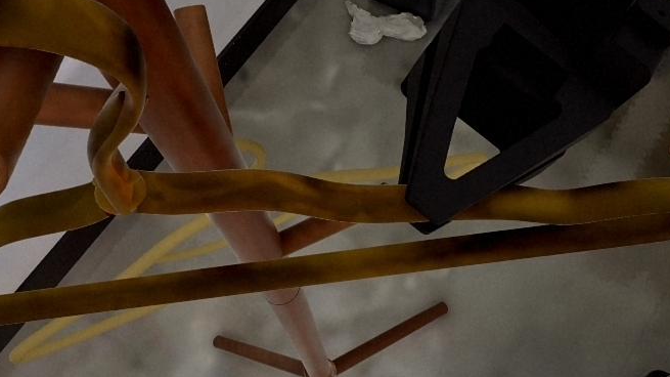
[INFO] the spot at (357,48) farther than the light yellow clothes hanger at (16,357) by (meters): 0.96
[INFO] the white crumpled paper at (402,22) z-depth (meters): 1.51
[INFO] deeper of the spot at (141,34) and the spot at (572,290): spot at (572,290)
